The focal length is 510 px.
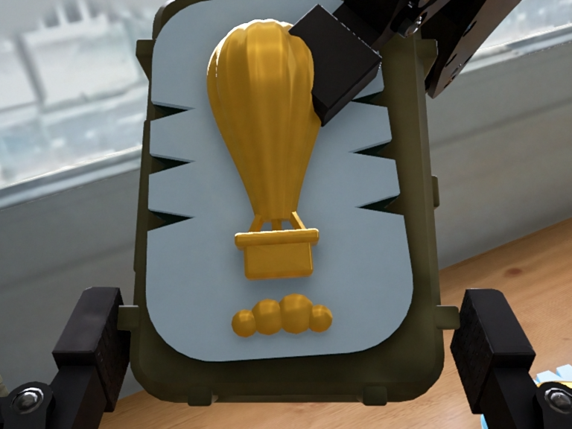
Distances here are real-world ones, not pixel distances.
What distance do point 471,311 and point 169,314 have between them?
0.194 ft

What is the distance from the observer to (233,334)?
96 millimetres

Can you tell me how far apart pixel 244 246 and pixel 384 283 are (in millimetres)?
28

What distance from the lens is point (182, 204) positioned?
10.2 centimetres

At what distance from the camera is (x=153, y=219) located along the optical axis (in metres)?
0.107

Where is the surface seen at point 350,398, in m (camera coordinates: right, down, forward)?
(0.014, 0.040, 0.109)

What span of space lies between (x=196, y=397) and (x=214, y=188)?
1.63 inches

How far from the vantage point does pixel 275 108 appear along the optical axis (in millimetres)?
98

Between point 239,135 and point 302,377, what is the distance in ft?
0.161

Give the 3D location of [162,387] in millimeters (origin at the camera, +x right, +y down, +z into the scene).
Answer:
(-24, 34, 100)

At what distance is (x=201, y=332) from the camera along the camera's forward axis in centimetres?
9.6

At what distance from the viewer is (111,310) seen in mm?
99

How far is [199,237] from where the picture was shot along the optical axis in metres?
0.101

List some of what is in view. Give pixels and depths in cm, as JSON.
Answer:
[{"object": "small olive case", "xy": [247, 191], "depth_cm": 10.1}]

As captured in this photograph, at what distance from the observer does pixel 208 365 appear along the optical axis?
3.92 inches
